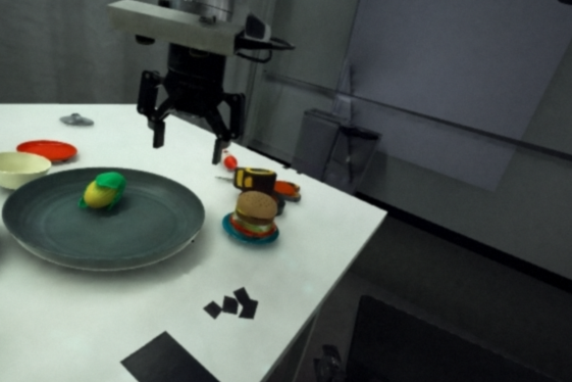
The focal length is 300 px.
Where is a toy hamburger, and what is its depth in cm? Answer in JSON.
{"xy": [251, 205], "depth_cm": 46.5}
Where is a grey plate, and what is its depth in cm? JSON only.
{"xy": [36, 211], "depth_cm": 41.0}
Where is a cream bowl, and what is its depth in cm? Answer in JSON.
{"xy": [4, 165], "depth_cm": 47.5}
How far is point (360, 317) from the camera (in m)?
0.394
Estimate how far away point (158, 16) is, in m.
0.293
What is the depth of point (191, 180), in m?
0.640
